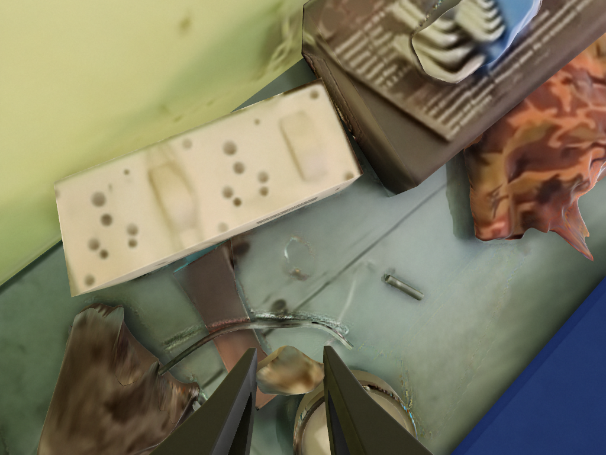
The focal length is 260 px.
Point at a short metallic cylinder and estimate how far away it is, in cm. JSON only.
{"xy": [399, 285], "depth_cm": 21.7}
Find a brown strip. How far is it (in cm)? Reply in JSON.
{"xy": [204, 284], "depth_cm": 21.6}
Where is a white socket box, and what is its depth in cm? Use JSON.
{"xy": [102, 220], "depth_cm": 16.6}
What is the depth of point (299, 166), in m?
0.171
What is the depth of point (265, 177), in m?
0.170
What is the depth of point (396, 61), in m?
0.180
